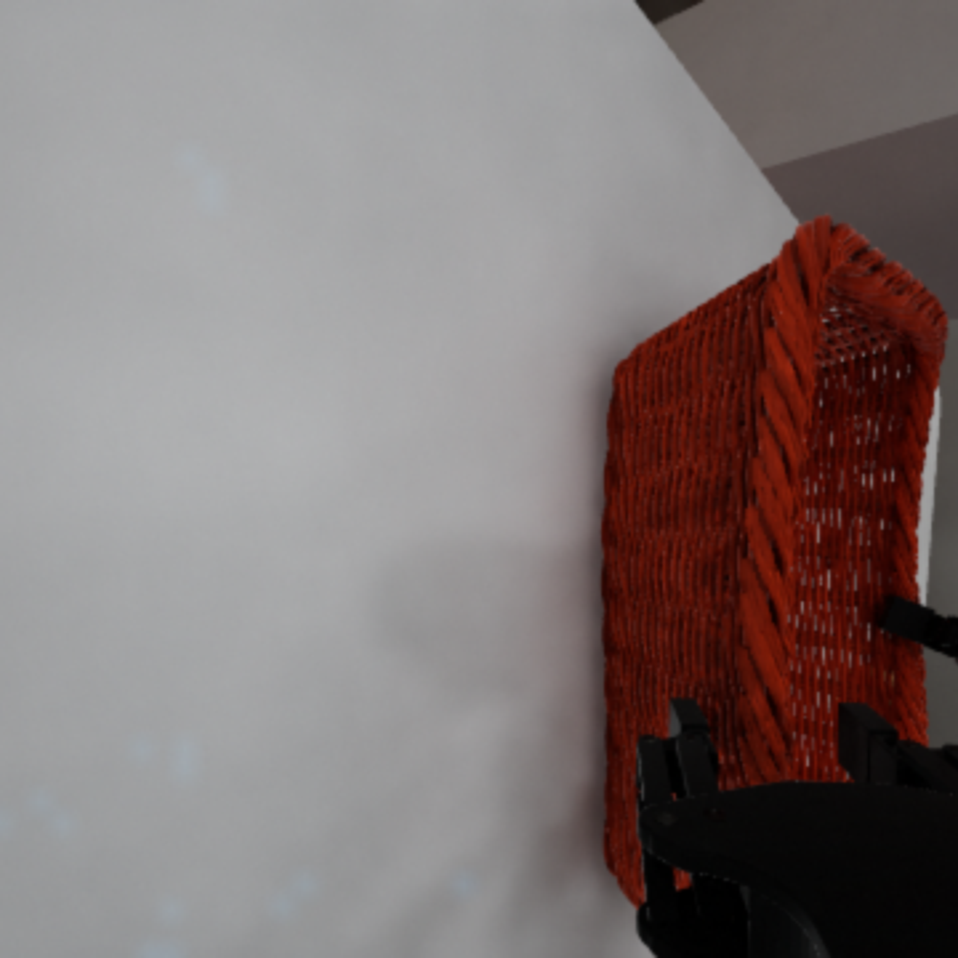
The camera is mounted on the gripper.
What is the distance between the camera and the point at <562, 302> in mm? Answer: 241 mm
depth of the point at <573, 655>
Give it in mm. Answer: 254 mm
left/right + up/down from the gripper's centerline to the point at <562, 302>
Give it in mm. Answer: left: 62 mm; up: 139 mm
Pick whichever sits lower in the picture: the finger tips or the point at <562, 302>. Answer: the finger tips
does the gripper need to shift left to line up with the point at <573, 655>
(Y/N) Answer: Y
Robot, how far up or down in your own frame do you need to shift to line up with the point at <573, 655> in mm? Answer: up: 3 mm
